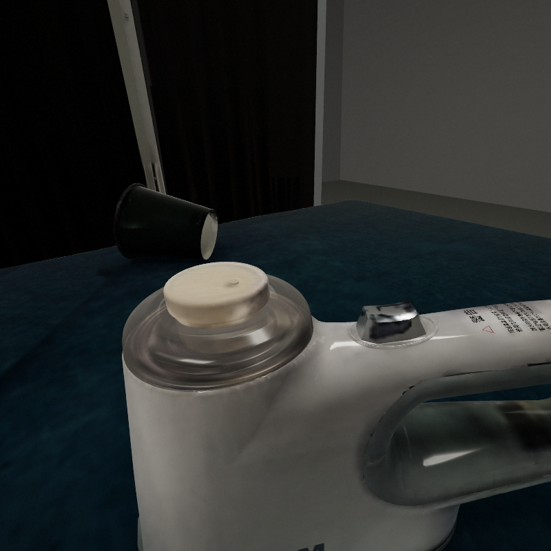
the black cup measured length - 0.11 meters
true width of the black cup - 0.07 meters
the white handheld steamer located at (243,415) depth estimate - 0.10 meters
